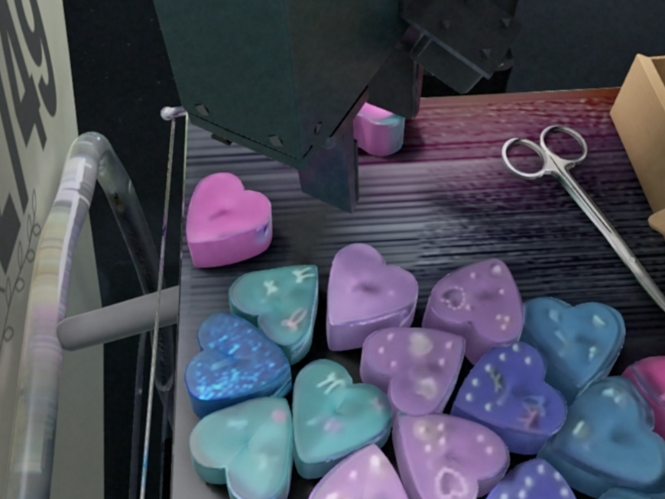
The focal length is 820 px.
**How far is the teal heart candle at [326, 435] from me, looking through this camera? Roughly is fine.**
About 12 in.

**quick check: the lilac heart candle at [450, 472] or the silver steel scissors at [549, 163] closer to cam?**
The lilac heart candle.

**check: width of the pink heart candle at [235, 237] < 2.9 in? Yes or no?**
Yes.

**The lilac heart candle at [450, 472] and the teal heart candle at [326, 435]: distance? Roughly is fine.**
About 2 in.

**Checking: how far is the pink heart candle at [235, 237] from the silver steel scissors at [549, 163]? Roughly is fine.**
About 7 in.

